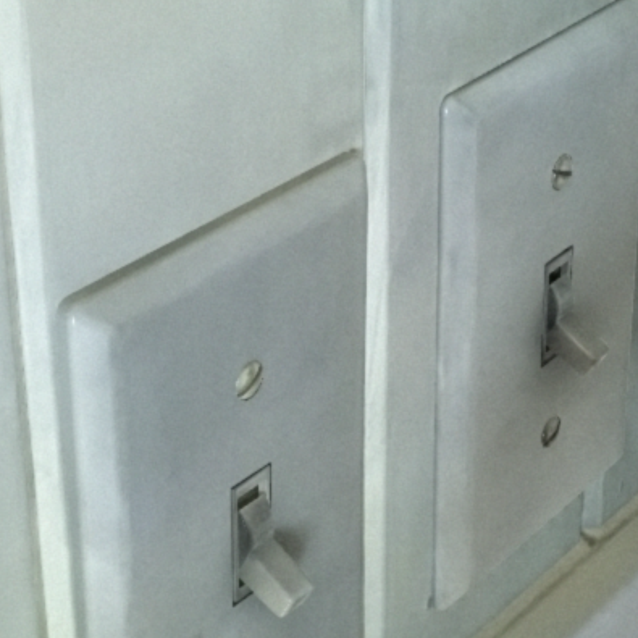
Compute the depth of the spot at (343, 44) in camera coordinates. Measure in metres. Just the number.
0.324
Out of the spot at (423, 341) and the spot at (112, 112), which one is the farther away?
spot at (423, 341)
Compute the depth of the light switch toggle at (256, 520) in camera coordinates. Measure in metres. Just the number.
0.330
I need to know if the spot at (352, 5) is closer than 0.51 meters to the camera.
yes
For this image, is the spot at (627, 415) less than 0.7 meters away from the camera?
yes
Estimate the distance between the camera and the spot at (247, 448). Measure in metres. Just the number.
0.325
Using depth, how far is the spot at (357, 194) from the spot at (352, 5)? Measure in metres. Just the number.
0.031
